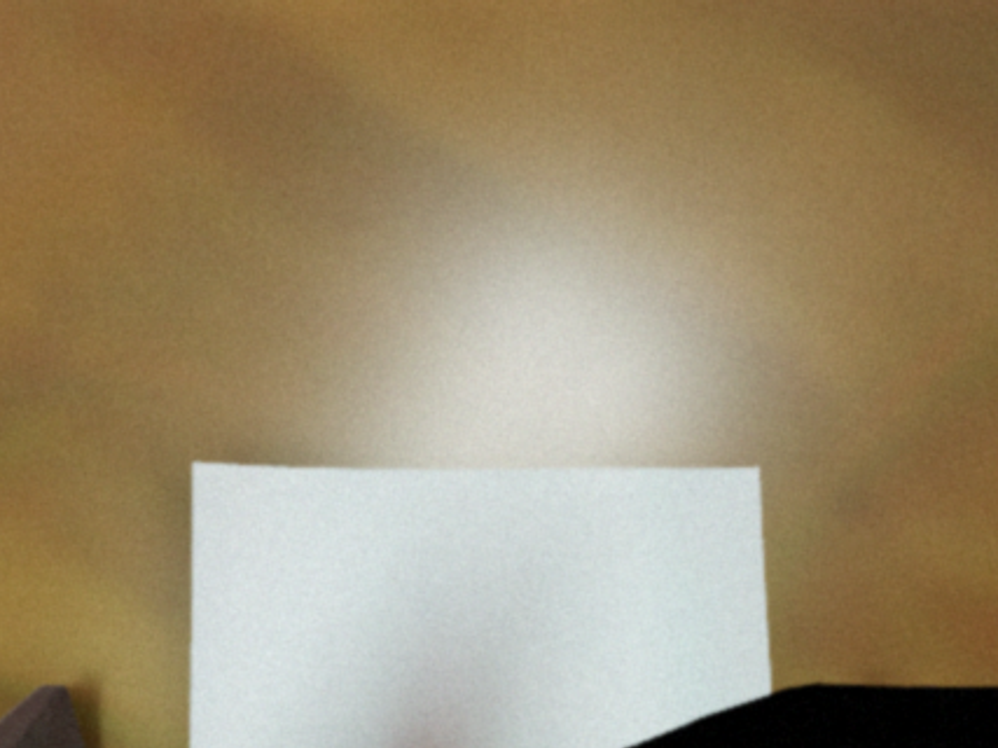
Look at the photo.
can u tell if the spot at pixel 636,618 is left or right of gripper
Right.
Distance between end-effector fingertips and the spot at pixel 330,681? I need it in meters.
0.022 meters.
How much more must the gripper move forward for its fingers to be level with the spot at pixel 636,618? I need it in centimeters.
1.6 centimeters.
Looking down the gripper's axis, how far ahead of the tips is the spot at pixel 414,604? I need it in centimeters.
1.7 centimeters.
